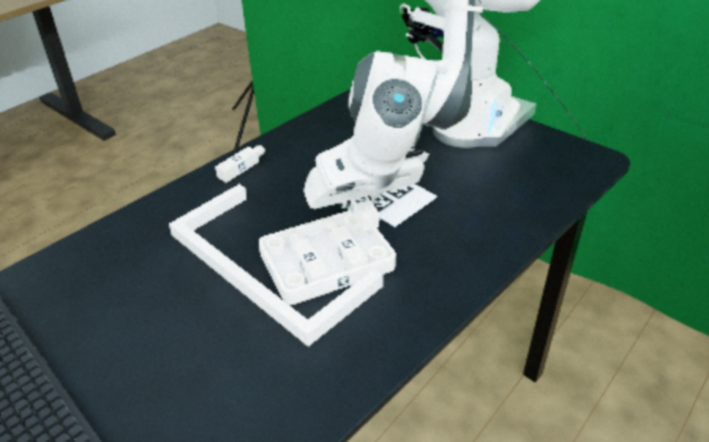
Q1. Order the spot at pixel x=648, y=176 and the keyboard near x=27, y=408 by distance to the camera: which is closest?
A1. The keyboard near x=27, y=408

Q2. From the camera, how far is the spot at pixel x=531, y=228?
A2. 116.2 centimetres

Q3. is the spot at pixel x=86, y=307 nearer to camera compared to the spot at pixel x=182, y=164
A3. Yes

